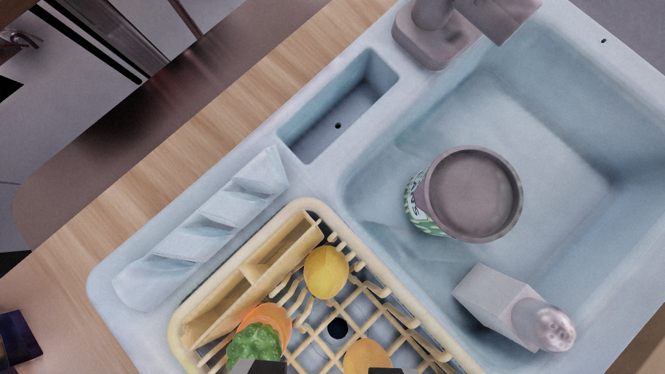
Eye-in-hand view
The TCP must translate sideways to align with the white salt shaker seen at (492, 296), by 11 cm right.
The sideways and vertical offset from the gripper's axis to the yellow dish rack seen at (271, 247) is 5 cm left and 3 cm up.
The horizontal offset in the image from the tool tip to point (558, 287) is 17 cm right.
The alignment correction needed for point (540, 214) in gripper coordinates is 18 cm right and 6 cm up.
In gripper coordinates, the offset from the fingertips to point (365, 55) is 3 cm right, 18 cm up and 9 cm forward.
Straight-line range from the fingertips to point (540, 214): 23 cm.
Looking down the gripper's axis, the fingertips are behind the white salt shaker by 9 cm.
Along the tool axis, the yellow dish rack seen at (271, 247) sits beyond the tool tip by 11 cm.
